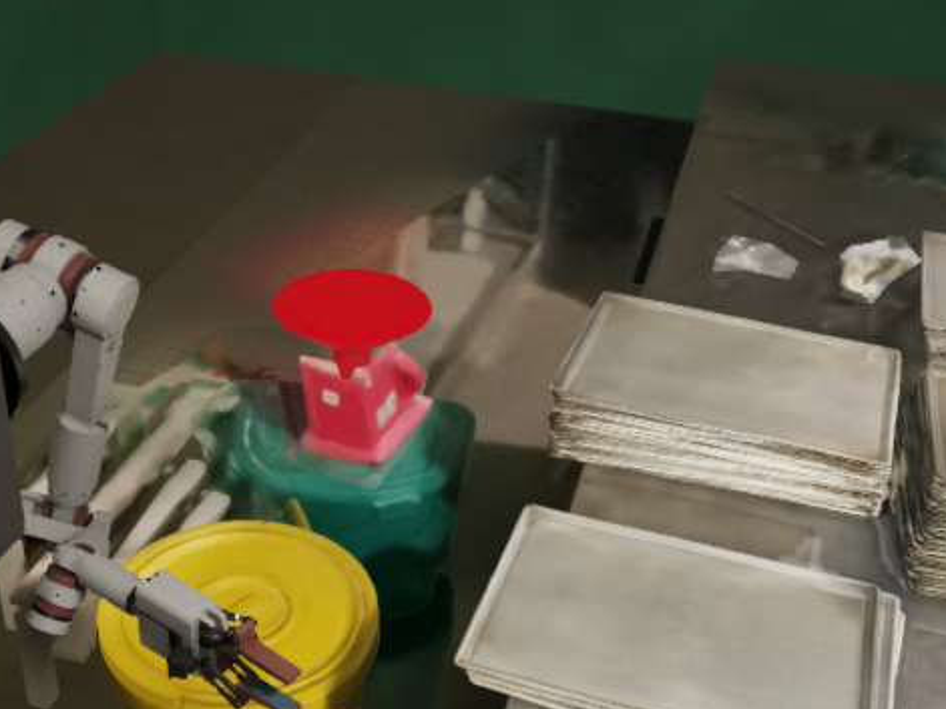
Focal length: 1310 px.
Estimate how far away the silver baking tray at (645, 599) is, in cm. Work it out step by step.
True size ≈ 46.4 cm
Edges: (490, 579), (875, 682)
Size in pixels = √((875 − 490)² + (682 − 579)²) = 399 px
Distance from the camera = focal length × true size / size in pixels = 1310 × 46.4 / 399 = 152.3 cm
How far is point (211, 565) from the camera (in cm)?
205.3
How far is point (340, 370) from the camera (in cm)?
263.3
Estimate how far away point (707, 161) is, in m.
2.88
